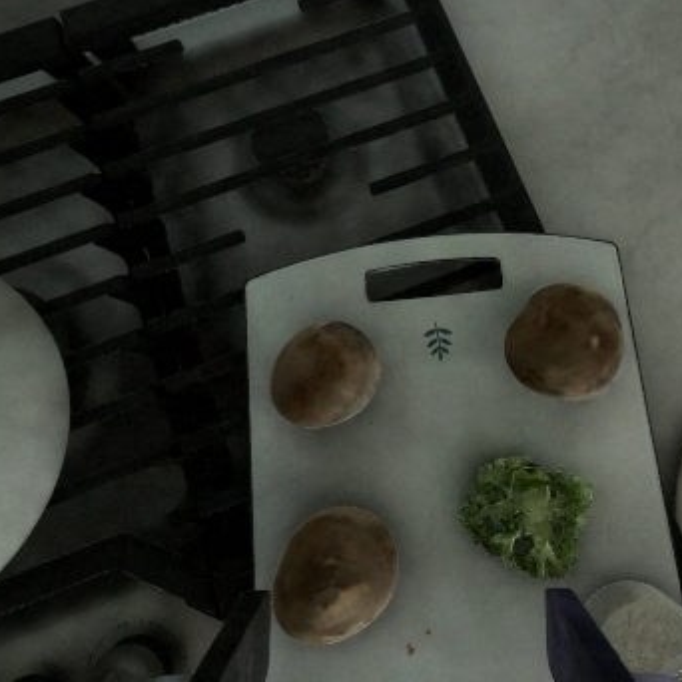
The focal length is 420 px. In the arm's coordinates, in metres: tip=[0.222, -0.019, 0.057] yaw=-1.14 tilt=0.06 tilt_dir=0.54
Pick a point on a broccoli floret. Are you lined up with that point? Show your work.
Broccoli floret: at (525, 509)
Going straight down, the gripper lands at: (407, 503)
Offset right in the image ≈ 0.053 m
Offset up in the image ≈ 0.008 m
Image right, in the arm's axes = (cos(yaw), sin(yaw)) = (cos(-1.14), sin(-1.14)) = (0.418, -0.909)
Image up, in the arm's axes = (-sin(yaw), cos(yaw)) = (0.909, 0.418)
Move = offset right * image right + offset up * image up = 0.053 * (0.418, -0.909) + 0.008 * (0.909, 0.418) = (0.029, -0.045) m
New position = tip + move = (0.222, -0.019) + (0.029, -0.045) = (0.251, -0.064) m
Length of the move = sqrt(0.029^2 + (-0.045)^2) = 0.054 m
Lined up (within 0.02 m)? 0.054 >= 0.02, so no
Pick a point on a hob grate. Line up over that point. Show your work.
Hob grate: at (88, 28)
Going straight down, the gripper lands at: (407, 503)
Offset right in the image ≈ -0.211 m
Offset up in the image ≈ 0.291 m
Image right, in the arm's axes = (cos(yaw), sin(yaw)) = (cos(-1.14), sin(-1.14)) = (0.418, -0.909)
Image up, in the arm's axes = (-sin(yaw), cos(yaw)) = (0.909, 0.418)
Move = offset right * image right + offset up * image up = -0.211 * (0.418, -0.909) + 0.291 * (0.909, 0.418) = (0.176, 0.313) m
New position = tip + move = (0.222, -0.019) + (0.176, 0.313) = (0.398, 0.294) m
Length of the move = sqrt(0.176^2 + 0.313^2) = 0.359 m
Lined up before the move (within 0.02 m)? 0.359 >= 0.02, so no
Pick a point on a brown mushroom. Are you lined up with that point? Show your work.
Brown mushroom: at (577, 328)
Going straight down, the gripper lands at: (407, 503)
Offset right in the image ≈ 0.075 m
Offset up in the image ≈ 0.087 m
Image right, in the arm's axes = (cos(yaw), sin(yaw)) = (cos(-1.14), sin(-1.14)) = (0.418, -0.909)
Image up, in the arm's axes = (-sin(yaw), cos(yaw)) = (0.909, 0.418)
Move = offset right * image right + offset up * image up = 0.075 * (0.418, -0.909) + 0.087 * (0.909, 0.418) = (0.110, -0.032) m
New position = tip + move = (0.222, -0.019) + (0.110, -0.032) = (0.332, -0.051) m
Length of the move = sqrt(0.110^2 + (-0.032)^2) = 0.115 m
Lined up (within 0.02 m)? 0.115 >= 0.02, so no
